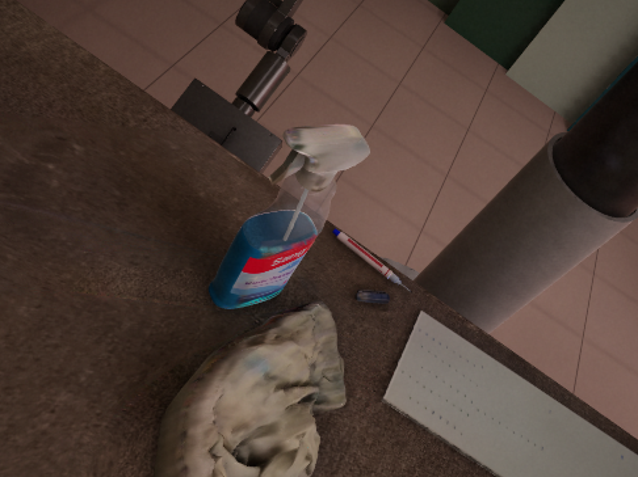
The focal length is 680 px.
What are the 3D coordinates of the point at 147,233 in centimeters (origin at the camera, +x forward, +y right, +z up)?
(75.6, -18.9, 0.5)

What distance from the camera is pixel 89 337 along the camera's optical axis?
66.2cm

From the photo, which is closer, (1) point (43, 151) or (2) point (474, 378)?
(1) point (43, 151)

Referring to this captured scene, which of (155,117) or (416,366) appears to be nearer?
(416,366)

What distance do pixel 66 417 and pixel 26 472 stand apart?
0.183 feet

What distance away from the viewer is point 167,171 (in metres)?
0.82

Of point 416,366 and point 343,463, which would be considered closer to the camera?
point 343,463

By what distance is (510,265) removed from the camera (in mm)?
1006

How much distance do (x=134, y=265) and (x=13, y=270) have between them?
117 millimetres

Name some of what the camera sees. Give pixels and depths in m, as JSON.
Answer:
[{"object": "blue spray bottle", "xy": [257, 248], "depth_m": 0.649}, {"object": "white board", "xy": [470, 393], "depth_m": 0.804}, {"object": "white marker", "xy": [345, 241], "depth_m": 0.858}, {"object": "blue marker cap", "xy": [382, 298], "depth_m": 0.824}, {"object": "crumpled rag", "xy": [212, 422], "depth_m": 0.607}]

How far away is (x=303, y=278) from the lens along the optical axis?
2.652 feet

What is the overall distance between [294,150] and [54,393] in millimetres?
314

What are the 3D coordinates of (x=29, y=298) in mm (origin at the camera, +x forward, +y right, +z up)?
(660, -279, -58)

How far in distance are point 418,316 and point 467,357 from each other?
78 mm

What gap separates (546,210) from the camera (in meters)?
0.93

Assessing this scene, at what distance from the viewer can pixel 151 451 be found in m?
0.62

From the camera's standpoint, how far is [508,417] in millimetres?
807

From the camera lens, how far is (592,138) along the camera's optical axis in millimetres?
868
